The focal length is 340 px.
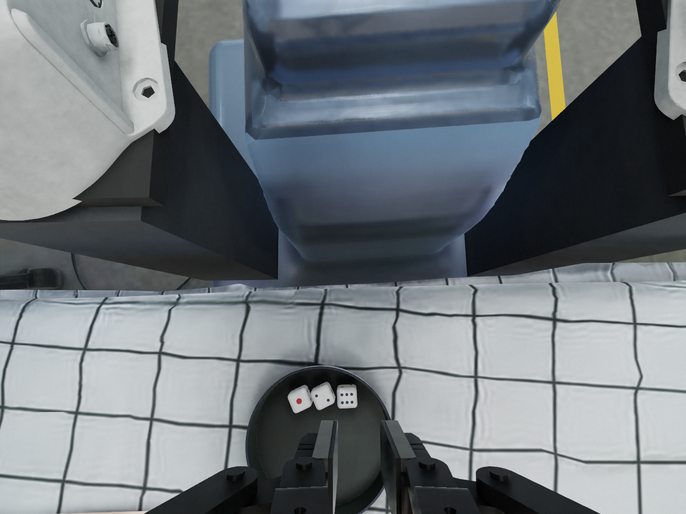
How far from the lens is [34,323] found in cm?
21.6

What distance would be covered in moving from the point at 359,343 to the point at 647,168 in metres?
0.250

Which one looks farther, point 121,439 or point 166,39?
point 166,39

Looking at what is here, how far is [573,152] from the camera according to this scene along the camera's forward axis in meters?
0.338

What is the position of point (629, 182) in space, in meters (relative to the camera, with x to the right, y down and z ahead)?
(0.226, -0.059, 0.272)

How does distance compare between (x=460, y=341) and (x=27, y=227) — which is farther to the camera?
(x=27, y=227)

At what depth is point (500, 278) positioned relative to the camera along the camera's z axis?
308 mm

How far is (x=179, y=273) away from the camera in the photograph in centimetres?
53.3

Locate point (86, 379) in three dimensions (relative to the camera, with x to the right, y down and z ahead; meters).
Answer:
(-0.156, 0.075, 0.210)

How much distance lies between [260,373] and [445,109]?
0.246 metres

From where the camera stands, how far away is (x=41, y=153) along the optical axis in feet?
0.605

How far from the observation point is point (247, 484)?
0.090 meters

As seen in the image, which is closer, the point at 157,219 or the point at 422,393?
the point at 422,393

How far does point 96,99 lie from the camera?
0.185 metres

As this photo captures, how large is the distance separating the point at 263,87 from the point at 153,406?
0.818 ft

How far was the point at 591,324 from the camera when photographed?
0.208 metres

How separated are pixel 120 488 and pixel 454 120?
0.348 m

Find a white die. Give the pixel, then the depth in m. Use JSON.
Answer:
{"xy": [295, 397], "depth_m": 0.191}
